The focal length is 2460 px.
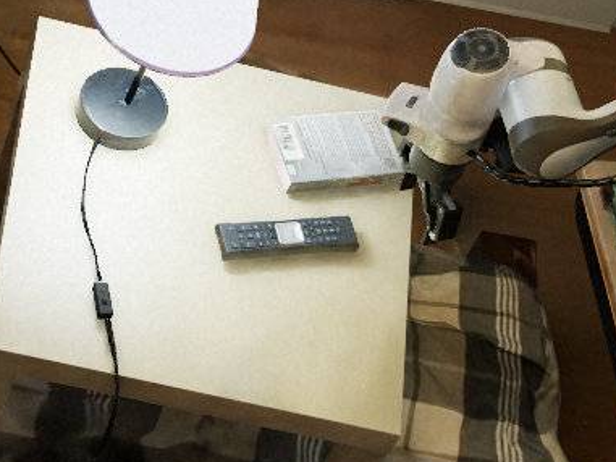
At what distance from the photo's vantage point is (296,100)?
3.442m

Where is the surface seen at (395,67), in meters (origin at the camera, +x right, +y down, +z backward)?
(0.176, -0.332, -5.013)

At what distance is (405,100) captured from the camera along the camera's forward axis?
10.218 feet

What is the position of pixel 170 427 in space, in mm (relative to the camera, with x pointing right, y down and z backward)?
(-198, 283, -3545)

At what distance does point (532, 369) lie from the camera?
380.6cm

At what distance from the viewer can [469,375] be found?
3.745 metres

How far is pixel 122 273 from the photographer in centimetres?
319.2

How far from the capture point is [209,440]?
3550mm

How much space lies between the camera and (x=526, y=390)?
376.8 cm

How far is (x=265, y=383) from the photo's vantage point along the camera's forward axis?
3161 mm

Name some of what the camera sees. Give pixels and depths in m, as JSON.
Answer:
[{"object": "book", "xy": [362, 157], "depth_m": 3.379}, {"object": "remote control", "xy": [249, 244], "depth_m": 3.246}]
